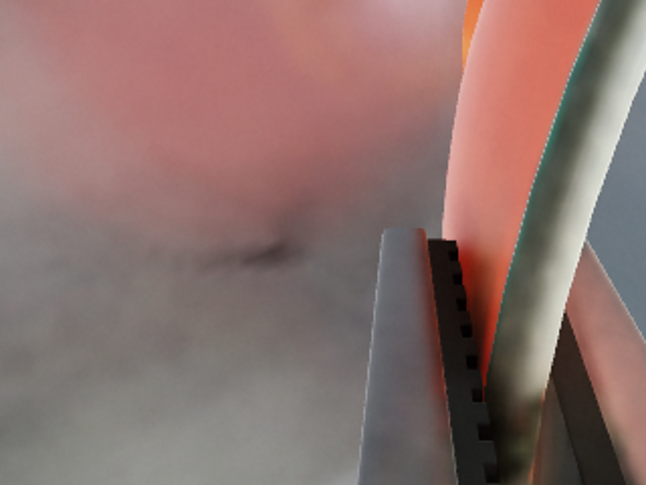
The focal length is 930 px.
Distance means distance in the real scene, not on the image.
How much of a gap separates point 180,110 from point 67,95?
0.022m

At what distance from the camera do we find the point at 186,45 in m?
0.172

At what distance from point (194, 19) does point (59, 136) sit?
0.032 meters

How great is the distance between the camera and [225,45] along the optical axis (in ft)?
0.579

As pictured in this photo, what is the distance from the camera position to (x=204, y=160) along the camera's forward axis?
0.186 metres

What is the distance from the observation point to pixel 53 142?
0.167 m

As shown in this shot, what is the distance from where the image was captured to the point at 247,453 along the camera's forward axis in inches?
9.01

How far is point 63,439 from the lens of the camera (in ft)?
0.650

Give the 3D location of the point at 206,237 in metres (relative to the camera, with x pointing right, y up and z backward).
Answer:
(-0.024, 0.002, -0.195)

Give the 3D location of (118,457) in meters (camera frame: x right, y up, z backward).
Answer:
(-0.043, -0.045, -0.208)

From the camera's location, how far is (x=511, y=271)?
7.3 centimetres

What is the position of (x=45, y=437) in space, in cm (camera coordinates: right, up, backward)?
(-5.5, -3.8, -19.6)

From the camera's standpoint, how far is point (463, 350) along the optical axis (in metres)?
0.081

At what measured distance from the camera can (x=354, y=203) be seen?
21.2 cm
